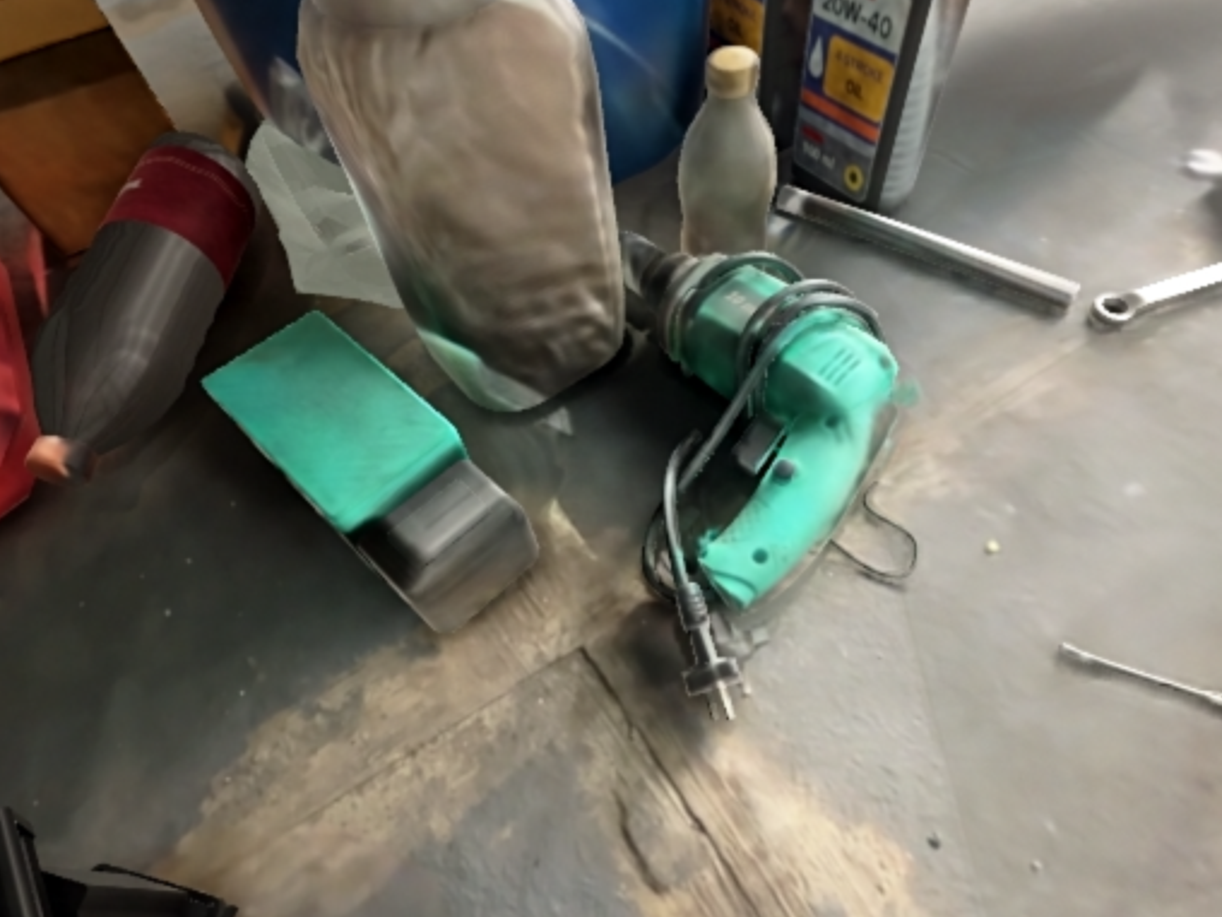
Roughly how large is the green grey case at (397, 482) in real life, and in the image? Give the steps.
True size ≈ 19.9 cm
Edge pixels: (264, 341), (501, 592)
Apparent size = √((501 − 264)² + (592 − 341)²) = 345 px
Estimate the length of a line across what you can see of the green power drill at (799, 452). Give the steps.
True size ≈ 17.1 cm
Edge pixels: (721, 598), (865, 332)
Apparent size = √((865 − 721)² + (598 − 332)²) = 302 px
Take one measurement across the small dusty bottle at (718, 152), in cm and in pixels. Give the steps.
True size ≈ 5.3 cm
Edge pixels: (681, 152), (773, 152)
Apparent size = 773 − 681 = 92 px
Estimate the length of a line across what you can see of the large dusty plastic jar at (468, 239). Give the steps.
True size ≈ 19.7 cm
Edge pixels: (441, 22), (490, 408)
Apparent size = √((490 − 441)² + (408 − 22)²) = 389 px
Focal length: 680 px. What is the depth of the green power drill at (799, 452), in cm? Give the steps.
Distance = focal length × true size ÷ apparent size = 680 × 17.1 ÷ 302 = 38.5 cm
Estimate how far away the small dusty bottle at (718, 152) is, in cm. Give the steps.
Distance = focal length × true size ÷ apparent size = 680 × 5.3 ÷ 92 = 39.2 cm
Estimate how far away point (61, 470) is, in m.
0.387
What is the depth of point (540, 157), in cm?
31.9
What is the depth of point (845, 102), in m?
0.471
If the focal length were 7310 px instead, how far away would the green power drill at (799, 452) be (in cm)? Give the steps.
Distance = focal length × true size ÷ apparent size = 7310 × 17.1 ÷ 302 = 413.9 cm
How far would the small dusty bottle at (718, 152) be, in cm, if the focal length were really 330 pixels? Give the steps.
Distance = focal length × true size ÷ apparent size = 330 × 5.3 ÷ 92 = 19.0 cm
